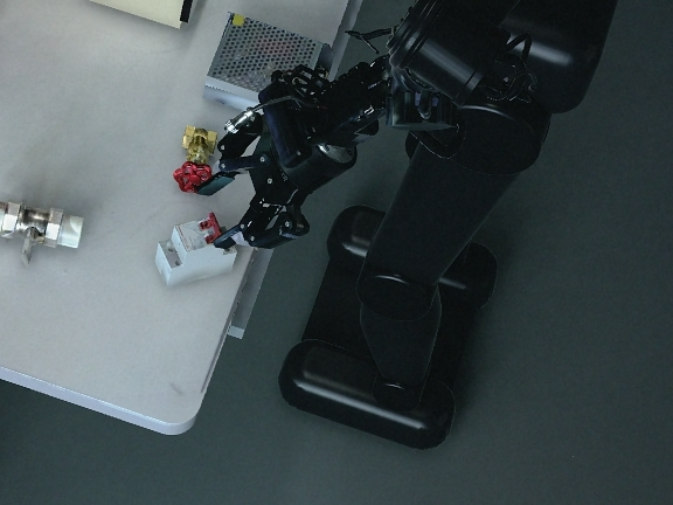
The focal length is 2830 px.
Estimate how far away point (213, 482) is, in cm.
368.8
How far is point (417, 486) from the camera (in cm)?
373.1
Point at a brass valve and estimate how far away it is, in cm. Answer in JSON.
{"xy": [201, 150], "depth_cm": 302.1}
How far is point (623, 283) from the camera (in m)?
3.95
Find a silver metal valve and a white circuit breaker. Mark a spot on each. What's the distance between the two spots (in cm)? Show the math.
Silver metal valve: pixel (57, 233), depth ≈ 293.1 cm
White circuit breaker: pixel (201, 261), depth ≈ 293.6 cm
Gap in the image plane ≈ 15.1 cm
Depth gap = 293.6 - 293.1 = 0.5 cm
Total distance = sqrt(gap in the image plane^2 + depth gap^2) = sqrt(15.1^2 + 0.5^2) = 15.1 cm
